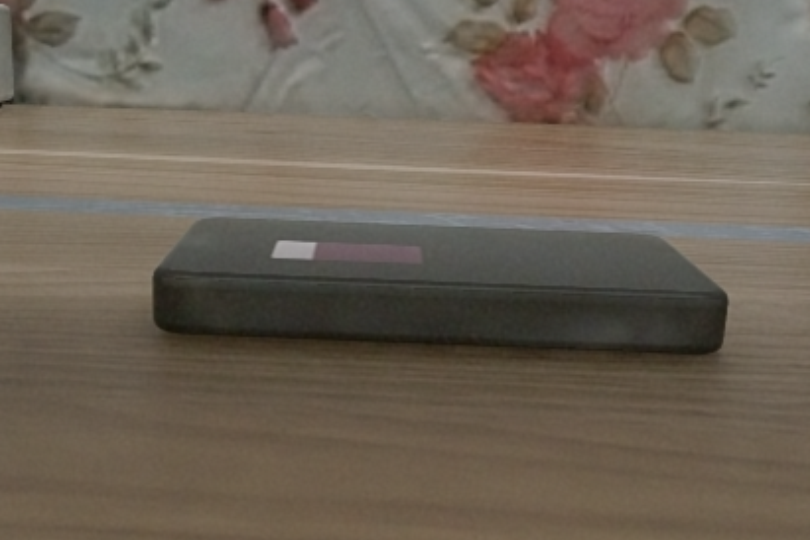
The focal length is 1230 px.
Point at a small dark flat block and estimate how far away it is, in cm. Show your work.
Pixel: (623, 298)
Edges: (153, 273), (726, 297)
Size in pixels = √((726 - 153)² + (297 - 273)²) = 574 px
Real size ≈ 9.5 cm
Distance from the camera = focal length × real size / size in pixels = 1230 × 9.5 / 574 = 20.4 cm
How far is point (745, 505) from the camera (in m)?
0.15
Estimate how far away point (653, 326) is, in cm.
20.4
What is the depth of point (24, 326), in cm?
21.3
